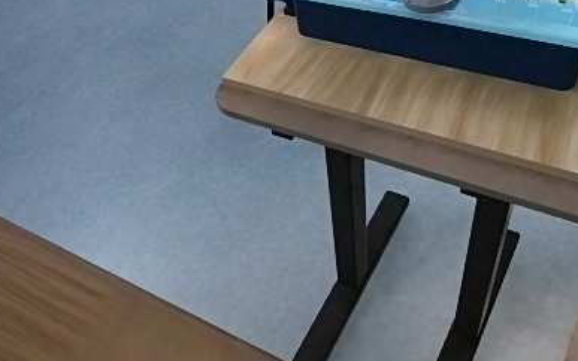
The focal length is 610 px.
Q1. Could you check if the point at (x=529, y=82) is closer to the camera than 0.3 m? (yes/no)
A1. no

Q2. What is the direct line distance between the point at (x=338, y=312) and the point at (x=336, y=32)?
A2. about 0.664 m

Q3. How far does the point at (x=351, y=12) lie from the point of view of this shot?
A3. about 0.768 m

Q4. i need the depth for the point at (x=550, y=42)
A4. about 0.667 m

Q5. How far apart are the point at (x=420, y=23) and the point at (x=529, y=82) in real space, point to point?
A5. about 0.139 m

